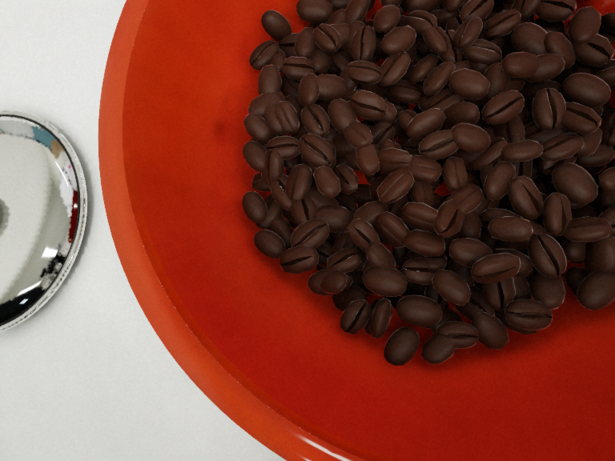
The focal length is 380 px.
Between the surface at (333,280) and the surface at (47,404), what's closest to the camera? surface at (333,280)
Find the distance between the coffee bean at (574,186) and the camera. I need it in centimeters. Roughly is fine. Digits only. 9
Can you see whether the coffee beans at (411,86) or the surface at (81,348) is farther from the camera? surface at (81,348)
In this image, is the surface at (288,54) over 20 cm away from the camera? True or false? False
